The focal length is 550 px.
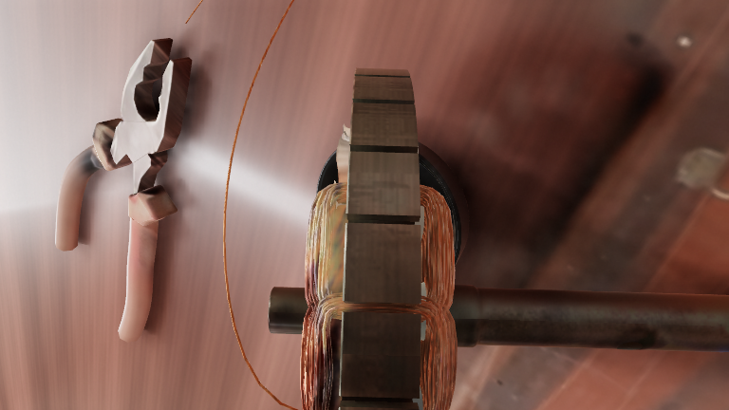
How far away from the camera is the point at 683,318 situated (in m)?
0.140

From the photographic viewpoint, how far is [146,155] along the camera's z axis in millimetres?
269

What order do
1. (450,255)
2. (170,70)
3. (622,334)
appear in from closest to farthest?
(450,255) < (622,334) < (170,70)

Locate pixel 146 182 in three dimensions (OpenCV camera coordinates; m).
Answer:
(-0.114, -0.012, 0.285)

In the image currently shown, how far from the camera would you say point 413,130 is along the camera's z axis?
0.328 feet

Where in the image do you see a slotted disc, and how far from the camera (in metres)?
[358, 310], 0.097 metres

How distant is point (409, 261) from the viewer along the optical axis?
87 mm

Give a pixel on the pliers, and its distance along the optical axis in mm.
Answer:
[143,120], 260 mm

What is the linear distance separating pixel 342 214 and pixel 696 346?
104 millimetres

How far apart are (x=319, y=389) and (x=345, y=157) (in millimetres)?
50

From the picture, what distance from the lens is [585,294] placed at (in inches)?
5.69

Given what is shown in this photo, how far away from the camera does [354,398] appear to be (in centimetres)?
9.4

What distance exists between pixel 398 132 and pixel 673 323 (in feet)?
0.309

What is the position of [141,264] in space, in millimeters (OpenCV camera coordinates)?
(-126, 33, 308)

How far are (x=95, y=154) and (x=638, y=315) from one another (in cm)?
26.9

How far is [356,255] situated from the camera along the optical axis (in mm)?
87

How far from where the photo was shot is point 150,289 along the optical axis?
32.6cm

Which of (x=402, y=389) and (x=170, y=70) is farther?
(x=170, y=70)

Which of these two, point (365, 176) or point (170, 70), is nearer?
point (365, 176)
